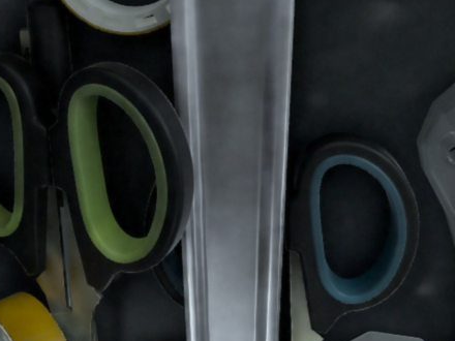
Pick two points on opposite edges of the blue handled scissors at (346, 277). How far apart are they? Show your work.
True size ≈ 2.9 cm
Edge pixels: (289, 275), (403, 280)
Apparent size = √((403 - 289)² + (280 - 275)²) = 114 px
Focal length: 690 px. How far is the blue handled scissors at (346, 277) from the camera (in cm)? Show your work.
Distance = focal length × true size / apparent size = 690 × 2.9 / 114 = 17.6 cm
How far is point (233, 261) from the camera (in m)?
0.16
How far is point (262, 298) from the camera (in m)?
0.16
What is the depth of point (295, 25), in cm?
16.3
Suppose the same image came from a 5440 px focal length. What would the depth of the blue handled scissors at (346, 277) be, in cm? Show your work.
Distance = focal length × true size / apparent size = 5440 × 2.9 / 114 = 138.4 cm
